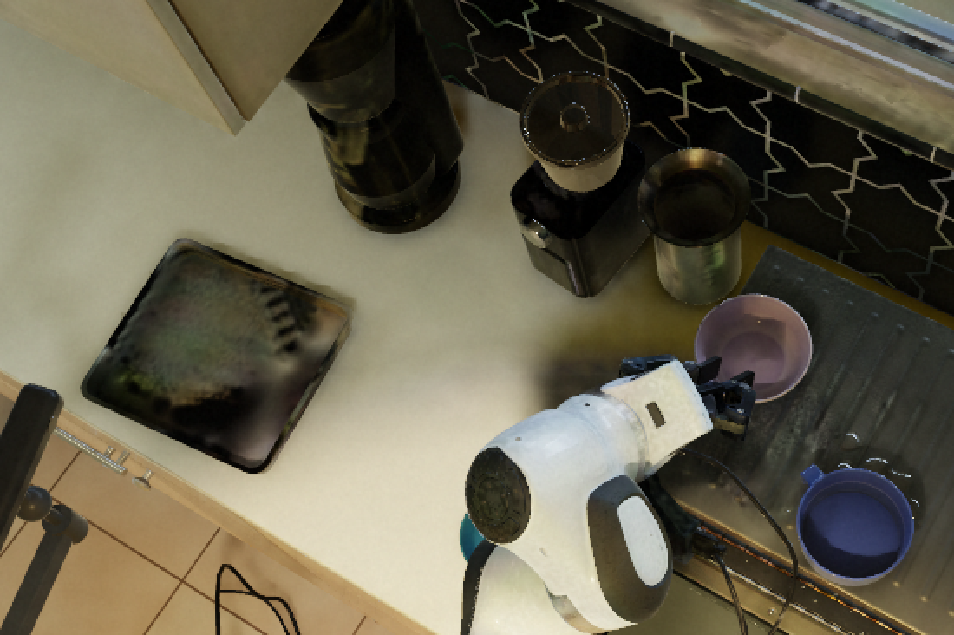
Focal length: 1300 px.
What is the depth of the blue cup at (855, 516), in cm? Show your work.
Physical size ~ 11.1 cm
Opposite edges: (850, 586), (859, 468)
Apparent size = sqrt((859 - 850)**2 + (586 - 468)**2) = 118 px
Depth = focal length * physical size / apparent size = 1300 * 11.1 / 118 = 122.3 cm
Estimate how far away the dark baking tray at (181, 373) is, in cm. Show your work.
Physical size ~ 24.4 cm
Opposite edges: (177, 440), (257, 267)
Apparent size = sqrt((257 - 177)**2 + (440 - 267)**2) = 191 px
Depth = focal length * physical size / apparent size = 1300 * 24.4 / 191 = 166.1 cm
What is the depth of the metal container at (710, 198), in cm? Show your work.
Physical size ~ 10.6 cm
Opposite edges: (647, 226), (740, 226)
Apparent size = 740 - 647 = 93 px
Depth = focal length * physical size / apparent size = 1300 * 10.6 / 93 = 148.2 cm
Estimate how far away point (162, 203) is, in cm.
177.1
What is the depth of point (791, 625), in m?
1.412
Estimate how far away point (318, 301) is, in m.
1.671
